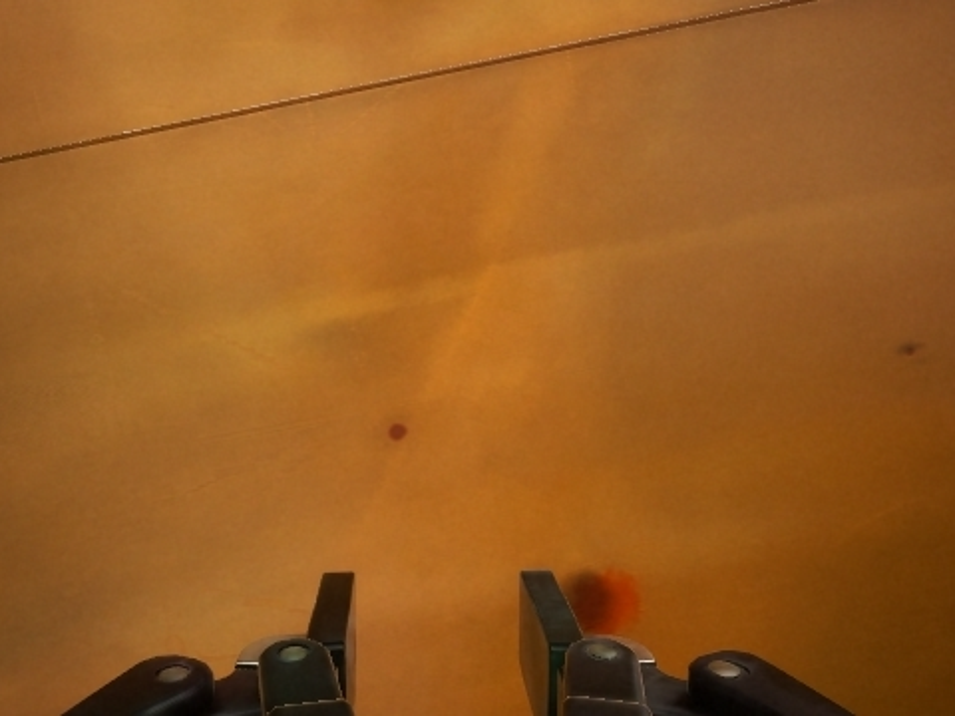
pixel (283, 303) left or right of hand ... left
end effector approach distance pixel (283, 303) ... 13.3 cm
Wrist camera up/down from the gripper's centerline toward pixel (283, 303) ... up
